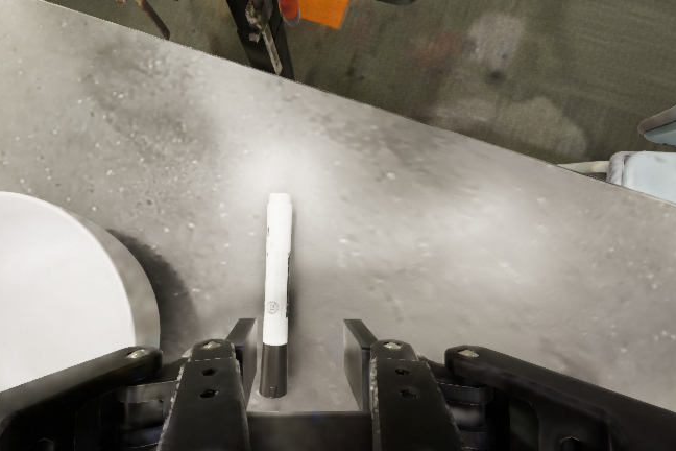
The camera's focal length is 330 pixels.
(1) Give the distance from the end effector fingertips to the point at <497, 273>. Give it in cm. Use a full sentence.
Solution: The Euclidean distance from the gripper fingertips to the point at <497, 273> is 14.7 centimetres.
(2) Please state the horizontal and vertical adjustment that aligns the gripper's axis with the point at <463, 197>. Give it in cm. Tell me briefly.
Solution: Move 10.8 centimetres right and 7.0 centimetres up.
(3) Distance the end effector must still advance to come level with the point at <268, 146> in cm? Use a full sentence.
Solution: The forward offset of the point at <268, 146> from the gripper's fingertips along the tool axis is 8.9 centimetres.
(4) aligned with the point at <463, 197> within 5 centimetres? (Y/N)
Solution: N
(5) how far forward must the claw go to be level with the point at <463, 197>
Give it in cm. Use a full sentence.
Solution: To be level with the point at <463, 197>, the gripper must still advance 7.4 centimetres.
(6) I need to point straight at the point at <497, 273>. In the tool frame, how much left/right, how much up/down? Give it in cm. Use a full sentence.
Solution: It's 12.7 centimetres right and 2.1 centimetres up in the gripper's frame.
